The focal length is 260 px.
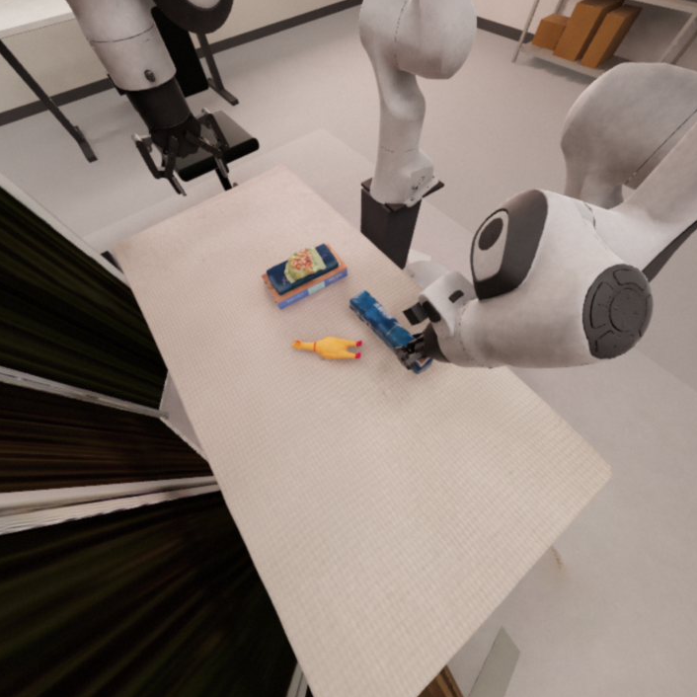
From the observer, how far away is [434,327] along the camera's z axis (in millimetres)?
343

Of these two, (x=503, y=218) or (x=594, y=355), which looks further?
(x=503, y=218)

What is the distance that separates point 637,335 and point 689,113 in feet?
1.043

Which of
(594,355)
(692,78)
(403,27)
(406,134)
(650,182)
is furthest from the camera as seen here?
(406,134)

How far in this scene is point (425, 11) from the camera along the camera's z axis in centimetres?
43.1

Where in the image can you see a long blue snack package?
(382, 321)

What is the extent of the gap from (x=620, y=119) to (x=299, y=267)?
0.543 meters

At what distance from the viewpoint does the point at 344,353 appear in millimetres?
553

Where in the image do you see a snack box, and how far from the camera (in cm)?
(301,289), 61.7 cm

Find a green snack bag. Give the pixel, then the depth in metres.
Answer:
(303,260), 0.601 metres

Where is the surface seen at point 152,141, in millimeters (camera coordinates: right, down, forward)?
(-329, -350, 412)

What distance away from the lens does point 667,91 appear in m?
0.294

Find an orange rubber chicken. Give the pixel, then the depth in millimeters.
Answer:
[328,348], 550 millimeters

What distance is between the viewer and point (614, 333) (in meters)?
0.192

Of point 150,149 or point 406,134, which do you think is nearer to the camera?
point 150,149

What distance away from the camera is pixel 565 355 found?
0.695 feet

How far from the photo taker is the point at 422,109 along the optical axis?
1.941 ft

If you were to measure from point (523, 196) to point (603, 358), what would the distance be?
16.1 centimetres

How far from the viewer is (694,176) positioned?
0.215m

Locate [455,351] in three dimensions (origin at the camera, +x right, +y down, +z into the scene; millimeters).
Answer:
(134, 1, 324)

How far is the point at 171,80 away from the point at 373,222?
614mm

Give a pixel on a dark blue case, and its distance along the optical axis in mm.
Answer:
[329,261], 627 mm
